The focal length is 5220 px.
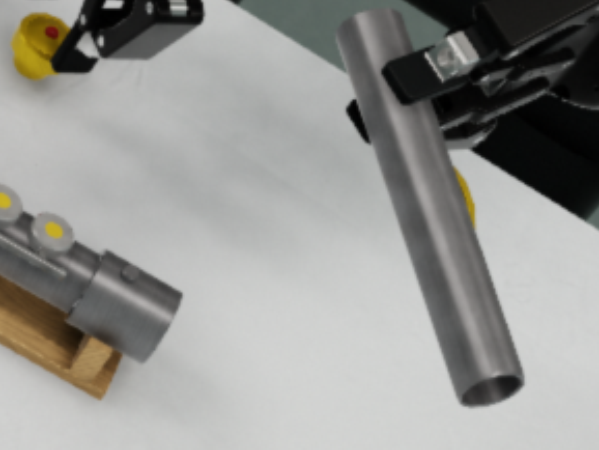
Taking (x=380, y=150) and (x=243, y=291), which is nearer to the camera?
(x=380, y=150)

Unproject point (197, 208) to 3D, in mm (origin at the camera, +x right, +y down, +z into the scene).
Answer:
(-50, -8, 2567)

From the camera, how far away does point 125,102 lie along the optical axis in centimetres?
258.8

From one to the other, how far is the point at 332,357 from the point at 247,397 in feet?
0.200

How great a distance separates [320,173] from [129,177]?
113 millimetres

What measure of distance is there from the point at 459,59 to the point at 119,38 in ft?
0.667

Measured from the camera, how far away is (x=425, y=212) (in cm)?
231.8

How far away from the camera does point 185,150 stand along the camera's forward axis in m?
2.587

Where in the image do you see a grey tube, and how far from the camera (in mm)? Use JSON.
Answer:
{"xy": [440, 245], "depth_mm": 2310}

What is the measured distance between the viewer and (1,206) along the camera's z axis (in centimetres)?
242.6

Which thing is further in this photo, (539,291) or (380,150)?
(539,291)

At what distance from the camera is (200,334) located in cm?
251.5

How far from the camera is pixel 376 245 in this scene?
2.607 m

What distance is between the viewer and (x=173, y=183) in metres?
2.569

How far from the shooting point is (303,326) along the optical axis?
2550 millimetres

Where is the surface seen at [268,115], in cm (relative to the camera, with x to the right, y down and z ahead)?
(-1.6, -5.5, 262.9)

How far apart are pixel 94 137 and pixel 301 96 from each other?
0.134 m
